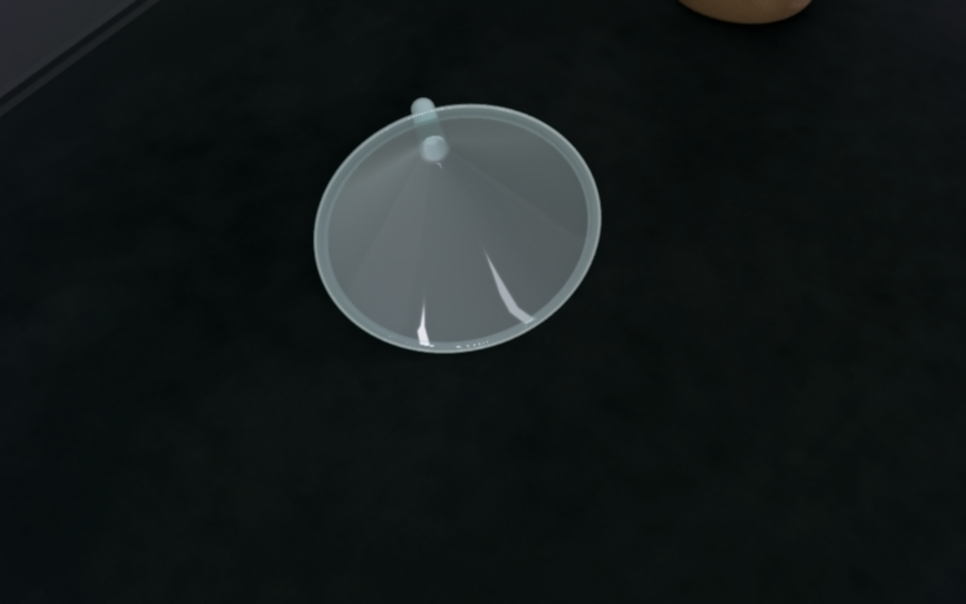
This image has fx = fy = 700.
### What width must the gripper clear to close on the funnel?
9.0 cm

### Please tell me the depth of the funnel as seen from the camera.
26.4 cm

